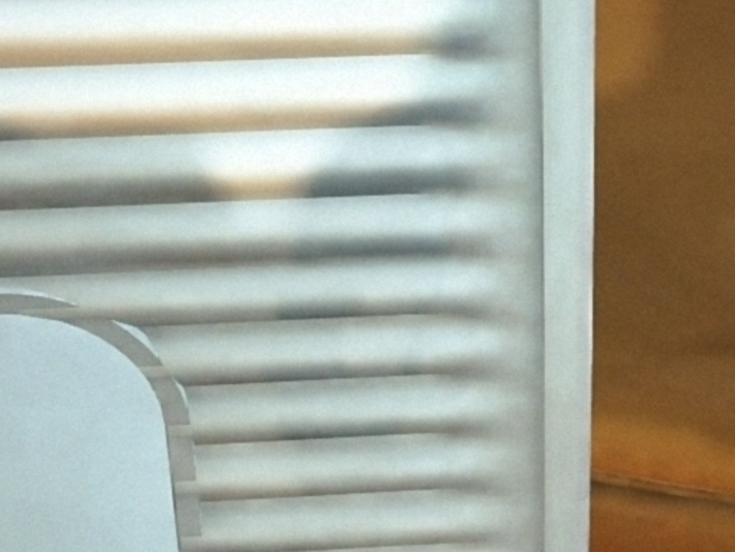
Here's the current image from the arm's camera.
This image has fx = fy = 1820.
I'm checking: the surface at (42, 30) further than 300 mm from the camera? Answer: Nope
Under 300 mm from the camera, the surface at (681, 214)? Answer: Nope
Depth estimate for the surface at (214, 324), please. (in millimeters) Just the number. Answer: 159
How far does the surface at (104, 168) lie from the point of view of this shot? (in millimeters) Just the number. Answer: 150
